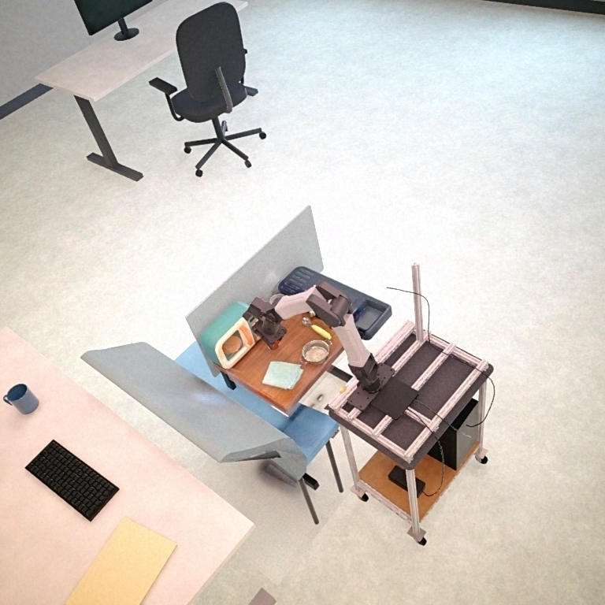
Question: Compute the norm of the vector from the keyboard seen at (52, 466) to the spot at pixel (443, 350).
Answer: Approx. 1.41 m.

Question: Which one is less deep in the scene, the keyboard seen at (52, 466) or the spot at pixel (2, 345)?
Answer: The keyboard seen at (52, 466).

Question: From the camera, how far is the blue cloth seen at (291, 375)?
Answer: Approx. 2.21 m.

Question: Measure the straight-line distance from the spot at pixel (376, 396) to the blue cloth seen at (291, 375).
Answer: Approx. 0.32 m.

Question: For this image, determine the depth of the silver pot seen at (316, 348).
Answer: Approx. 2.29 m.

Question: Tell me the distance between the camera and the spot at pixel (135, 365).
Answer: Approx. 2.26 m.

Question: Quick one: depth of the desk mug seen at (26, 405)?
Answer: Approx. 2.25 m.

